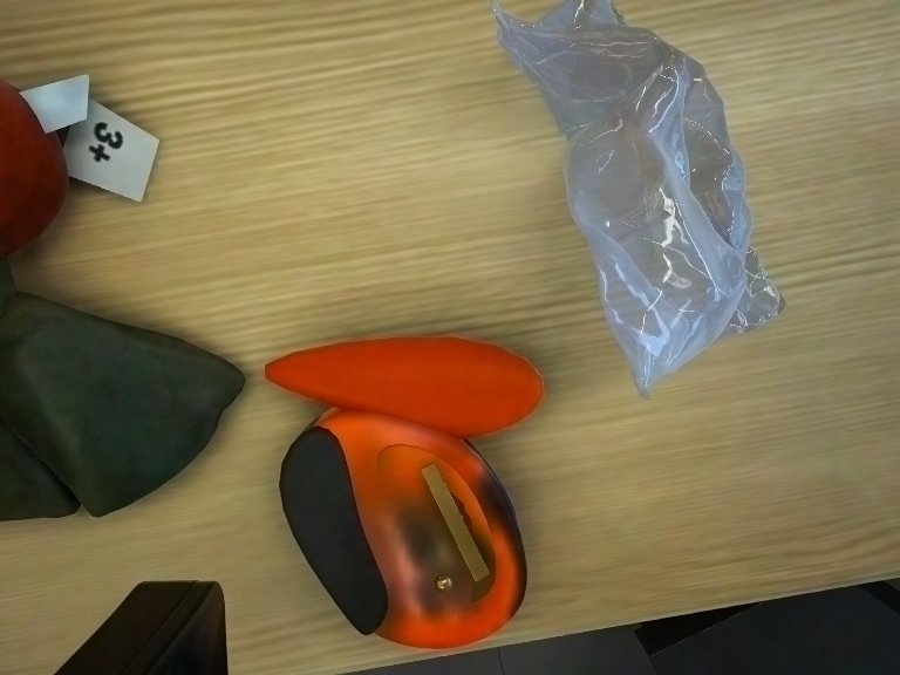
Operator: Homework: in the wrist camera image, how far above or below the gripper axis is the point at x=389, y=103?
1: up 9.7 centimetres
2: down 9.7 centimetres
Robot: 1
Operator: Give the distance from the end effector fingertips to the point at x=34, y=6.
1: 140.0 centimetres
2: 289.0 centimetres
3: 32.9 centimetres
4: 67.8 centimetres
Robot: 3
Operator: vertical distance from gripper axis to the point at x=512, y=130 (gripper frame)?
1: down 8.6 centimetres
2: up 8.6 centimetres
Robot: 2
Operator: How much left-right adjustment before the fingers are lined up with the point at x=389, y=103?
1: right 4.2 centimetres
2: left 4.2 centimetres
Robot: 2
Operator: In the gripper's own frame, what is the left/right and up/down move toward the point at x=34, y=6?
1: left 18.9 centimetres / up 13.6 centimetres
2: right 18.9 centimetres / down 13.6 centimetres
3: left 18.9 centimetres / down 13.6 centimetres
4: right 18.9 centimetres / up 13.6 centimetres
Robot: 1
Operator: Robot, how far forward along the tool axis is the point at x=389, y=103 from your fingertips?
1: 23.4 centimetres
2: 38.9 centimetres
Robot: 1
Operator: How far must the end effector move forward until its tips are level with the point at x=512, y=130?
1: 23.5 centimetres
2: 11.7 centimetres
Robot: 1
